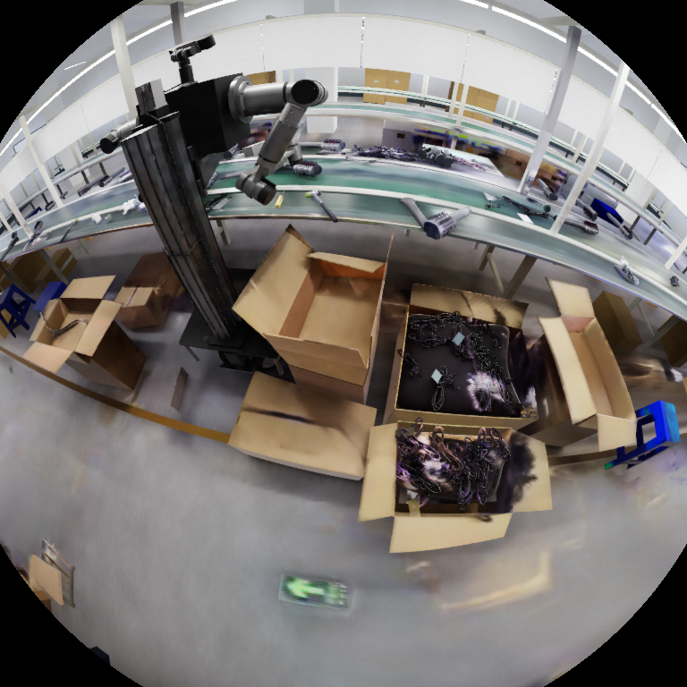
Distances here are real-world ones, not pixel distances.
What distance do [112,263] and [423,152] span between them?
9.316 ft

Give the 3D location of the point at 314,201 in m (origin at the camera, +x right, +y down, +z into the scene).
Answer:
(-0.120, -0.584, 1.023)

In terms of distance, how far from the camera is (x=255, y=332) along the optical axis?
1.148 meters

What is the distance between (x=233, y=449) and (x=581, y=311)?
1844 millimetres

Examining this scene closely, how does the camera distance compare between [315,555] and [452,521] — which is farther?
[315,555]

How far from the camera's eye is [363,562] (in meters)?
0.923

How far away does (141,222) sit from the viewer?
1.015m

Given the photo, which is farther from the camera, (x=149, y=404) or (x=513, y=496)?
(x=149, y=404)

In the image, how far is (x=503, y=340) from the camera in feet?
3.896

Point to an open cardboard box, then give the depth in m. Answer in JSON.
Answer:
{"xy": [301, 318], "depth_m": 1.037}

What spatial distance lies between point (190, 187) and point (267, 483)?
1187 millimetres

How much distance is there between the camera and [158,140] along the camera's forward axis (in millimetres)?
425

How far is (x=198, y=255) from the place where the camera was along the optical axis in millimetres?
747

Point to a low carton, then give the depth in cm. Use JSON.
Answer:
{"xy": [312, 441], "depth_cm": 98.0}

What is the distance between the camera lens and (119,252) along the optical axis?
2019 mm

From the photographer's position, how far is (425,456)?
0.875 m

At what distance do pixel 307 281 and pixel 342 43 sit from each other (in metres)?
1.244

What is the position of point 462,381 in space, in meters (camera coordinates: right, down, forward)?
(0.476, 0.153, 1.023)

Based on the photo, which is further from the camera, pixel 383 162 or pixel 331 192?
pixel 383 162
